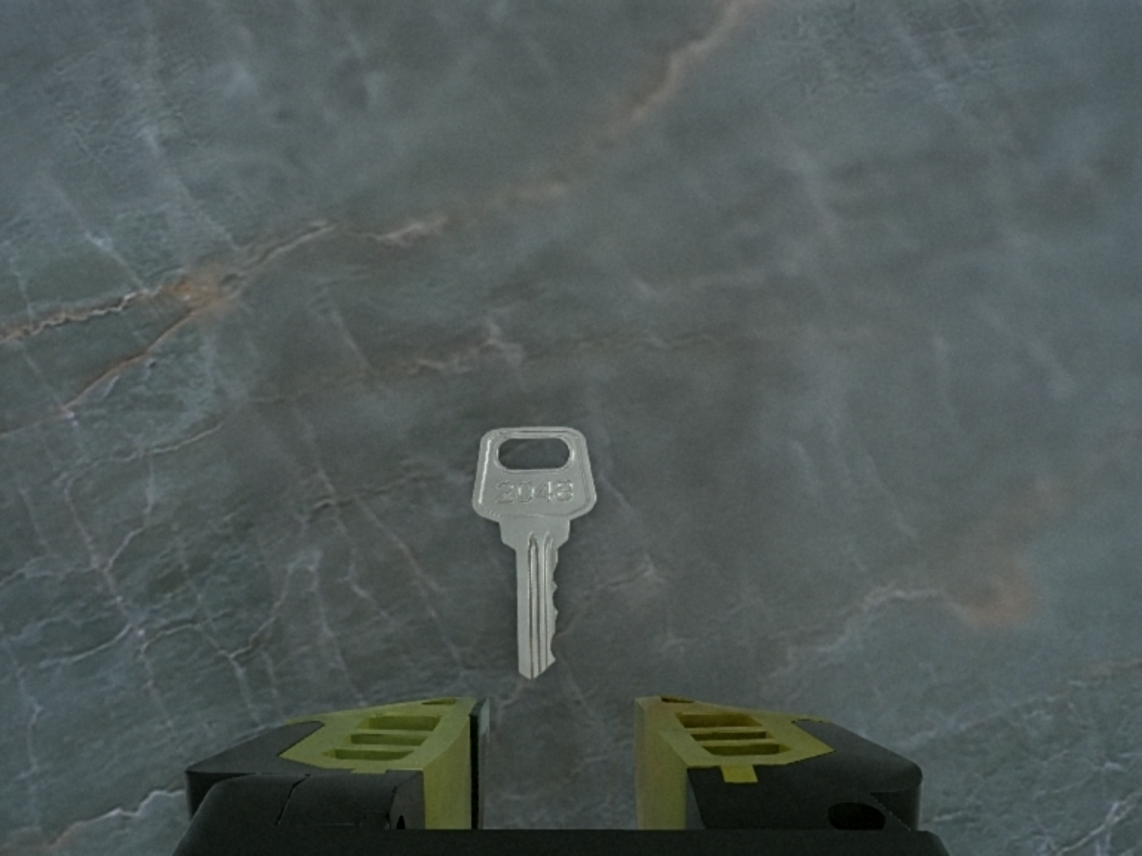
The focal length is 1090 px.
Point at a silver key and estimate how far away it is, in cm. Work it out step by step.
Pixel: (544, 511)
Endpoints: (533, 426), (533, 679)
Size in pixels = 679 - 426 = 253 px
Physical size: about 5.1 cm
Distance = focal length * physical size / size in pixels = 1090 * 5.1 / 253 = 22.0 cm
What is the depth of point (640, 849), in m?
0.10
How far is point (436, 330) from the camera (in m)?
0.22
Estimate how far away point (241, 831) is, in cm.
9.8
